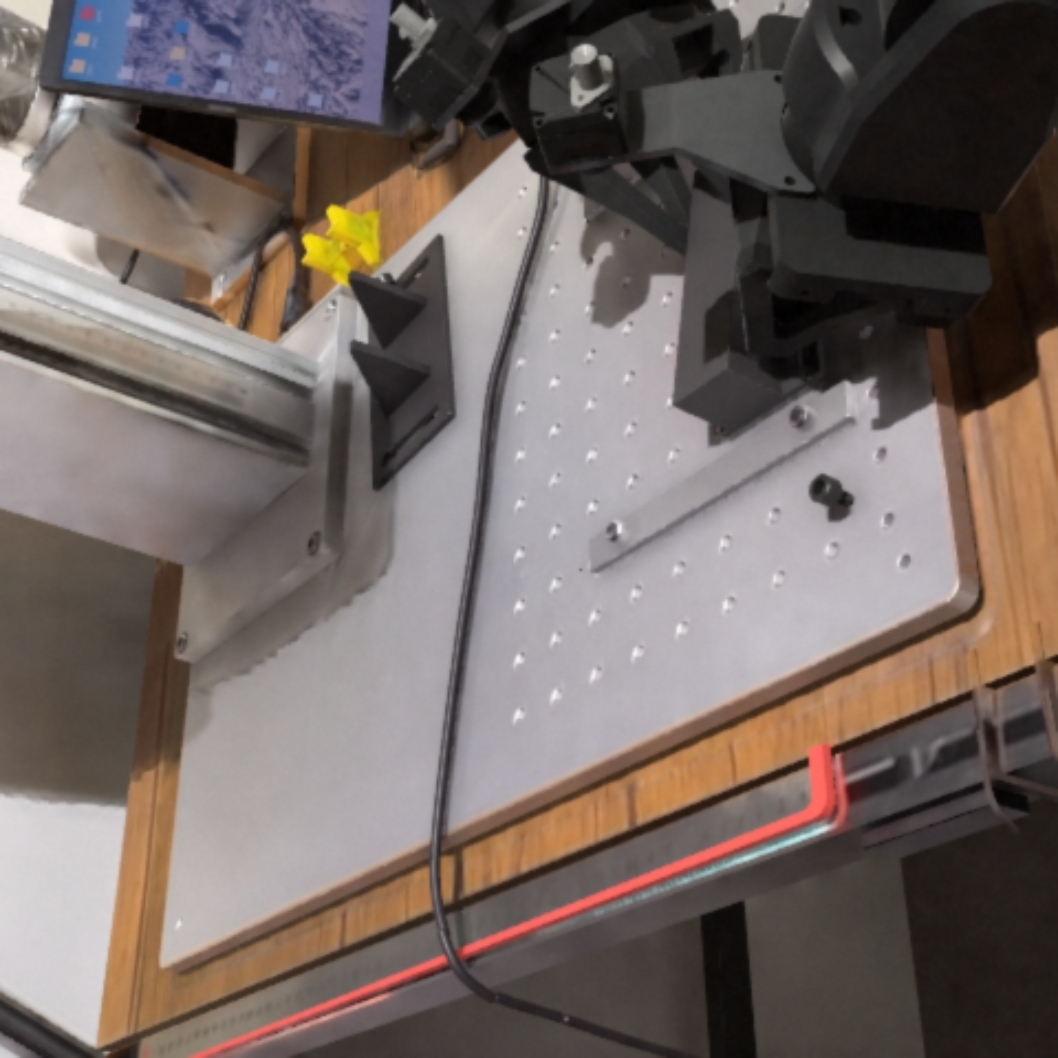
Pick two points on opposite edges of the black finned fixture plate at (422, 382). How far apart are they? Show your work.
Actual size ≈ 4.6 cm
Edge pixels: (357, 366), (451, 359)
Size in the image = √((451 − 357)² + (366 − 359)²) = 94 px
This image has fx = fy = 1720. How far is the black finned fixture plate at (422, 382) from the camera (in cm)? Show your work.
Distance from the camera = focal length × actual size ÷ size in the image = 1720 × 4.6 ÷ 94 = 84.2 cm
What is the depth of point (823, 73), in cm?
47.4
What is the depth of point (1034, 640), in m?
0.513
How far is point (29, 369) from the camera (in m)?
0.845
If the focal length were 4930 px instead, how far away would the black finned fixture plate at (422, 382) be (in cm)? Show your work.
Distance from the camera = focal length × actual size ÷ size in the image = 4930 × 4.6 ÷ 94 = 241.3 cm
